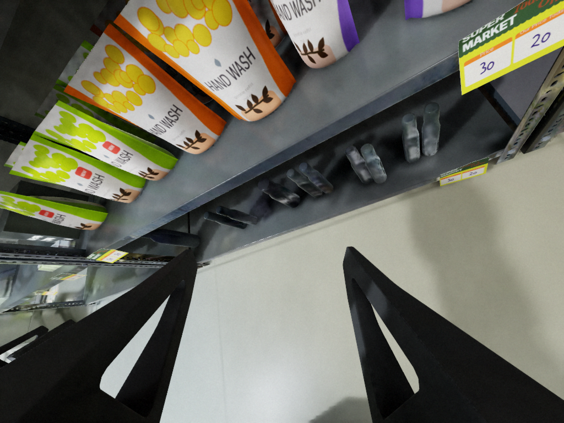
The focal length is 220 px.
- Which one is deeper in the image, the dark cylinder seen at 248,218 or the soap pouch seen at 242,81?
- Of the soap pouch seen at 242,81 and the dark cylinder seen at 248,218, the camera is farther from the dark cylinder.
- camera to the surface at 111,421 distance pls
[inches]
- From where the picture was taken, the surface at 111,421 is about 2.5in away.
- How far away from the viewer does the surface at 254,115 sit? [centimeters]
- The surface at 254,115 lies at roughly 38.6cm from the camera.
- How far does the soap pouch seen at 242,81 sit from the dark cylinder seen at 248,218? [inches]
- As the crow flies, the dark cylinder seen at 248,218 to the soap pouch seen at 242,81 is 20.8in.
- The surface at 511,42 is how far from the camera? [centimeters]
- The z-distance from the camera to the surface at 511,42 is 24.6cm.
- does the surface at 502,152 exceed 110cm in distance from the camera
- No.
